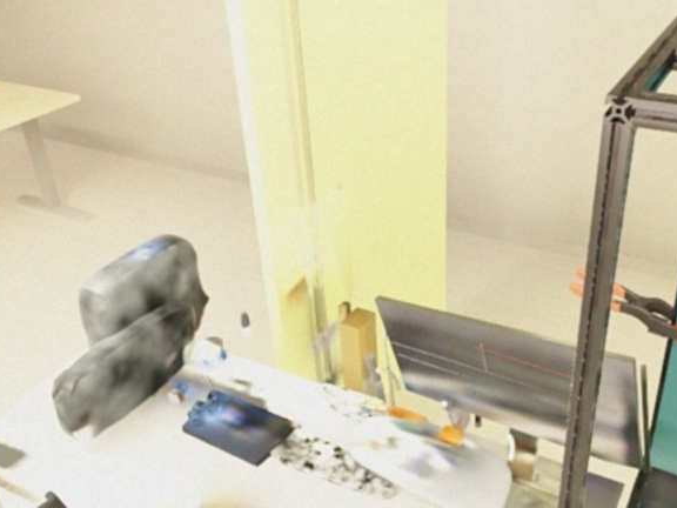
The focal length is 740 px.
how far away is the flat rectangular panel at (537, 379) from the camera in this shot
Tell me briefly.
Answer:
The flat rectangular panel at (537, 379) sits about 137 cm away.
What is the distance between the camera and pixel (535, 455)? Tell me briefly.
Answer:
Approximately 148 cm.
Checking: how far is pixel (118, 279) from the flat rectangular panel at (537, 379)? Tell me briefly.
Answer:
Roughly 95 cm in a straight line.
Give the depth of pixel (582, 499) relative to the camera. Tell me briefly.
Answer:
It's roughly 69 cm from the lens.
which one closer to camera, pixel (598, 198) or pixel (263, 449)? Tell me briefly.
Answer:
Pixel (598, 198), I think.
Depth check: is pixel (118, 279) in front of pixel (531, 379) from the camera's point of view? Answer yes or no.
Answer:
No
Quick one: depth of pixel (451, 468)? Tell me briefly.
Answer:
Maybe 154 cm.
